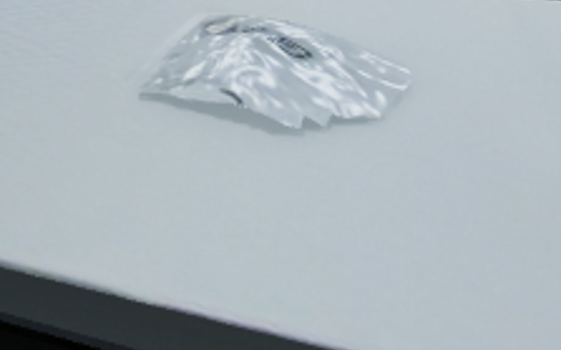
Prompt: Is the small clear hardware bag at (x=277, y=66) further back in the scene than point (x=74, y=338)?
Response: Nope

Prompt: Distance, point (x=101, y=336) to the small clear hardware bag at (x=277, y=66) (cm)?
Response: About 17.8 cm apart.

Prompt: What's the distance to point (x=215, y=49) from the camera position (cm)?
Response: About 43.2 cm from the camera.

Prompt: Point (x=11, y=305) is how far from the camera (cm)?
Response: It's roughly 34.8 cm from the lens.

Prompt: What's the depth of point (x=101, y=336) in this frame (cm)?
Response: I'd estimate 33.8 cm.

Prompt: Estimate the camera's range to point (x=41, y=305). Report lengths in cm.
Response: Maybe 33.9 cm.

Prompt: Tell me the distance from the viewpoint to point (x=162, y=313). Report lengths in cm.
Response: 30.8 cm, roughly.

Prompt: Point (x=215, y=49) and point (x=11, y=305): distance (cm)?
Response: Roughly 19.0 cm in a straight line.

